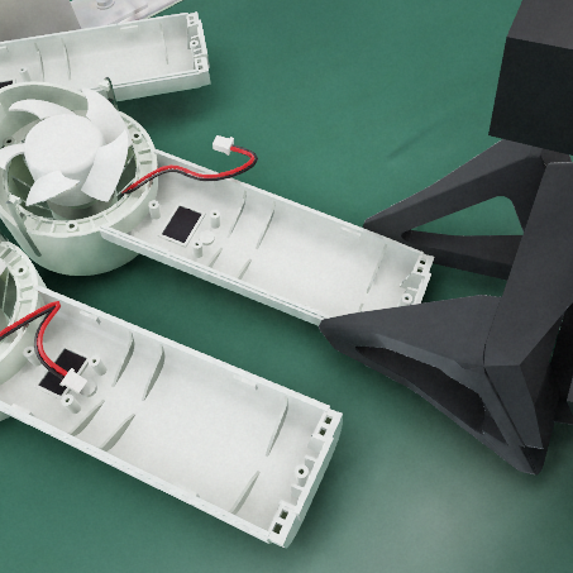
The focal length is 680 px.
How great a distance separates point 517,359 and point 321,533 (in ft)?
0.310

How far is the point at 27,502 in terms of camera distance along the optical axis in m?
0.234

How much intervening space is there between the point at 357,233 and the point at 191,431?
0.312 feet

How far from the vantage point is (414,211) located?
23.5 cm

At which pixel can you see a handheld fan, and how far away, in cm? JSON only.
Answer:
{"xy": [66, 206], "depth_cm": 27.2}

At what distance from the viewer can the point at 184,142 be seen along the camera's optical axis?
316 mm

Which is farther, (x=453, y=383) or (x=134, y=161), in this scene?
(x=134, y=161)

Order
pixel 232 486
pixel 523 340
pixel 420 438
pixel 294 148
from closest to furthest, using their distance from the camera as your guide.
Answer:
pixel 523 340, pixel 232 486, pixel 420 438, pixel 294 148

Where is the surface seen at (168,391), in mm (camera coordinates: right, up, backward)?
(-39, -35, -225)

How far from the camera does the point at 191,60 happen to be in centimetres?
31.8

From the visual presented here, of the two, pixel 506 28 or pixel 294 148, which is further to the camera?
pixel 506 28

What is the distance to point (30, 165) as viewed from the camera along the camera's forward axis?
24.6 centimetres

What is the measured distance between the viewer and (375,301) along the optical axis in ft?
0.835

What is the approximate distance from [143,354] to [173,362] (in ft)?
0.039

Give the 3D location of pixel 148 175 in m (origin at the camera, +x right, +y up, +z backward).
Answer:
(-0.052, 0.042, -0.256)

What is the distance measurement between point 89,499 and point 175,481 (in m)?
0.044

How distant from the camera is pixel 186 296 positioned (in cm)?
27.1

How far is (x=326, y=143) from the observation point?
1.005 ft
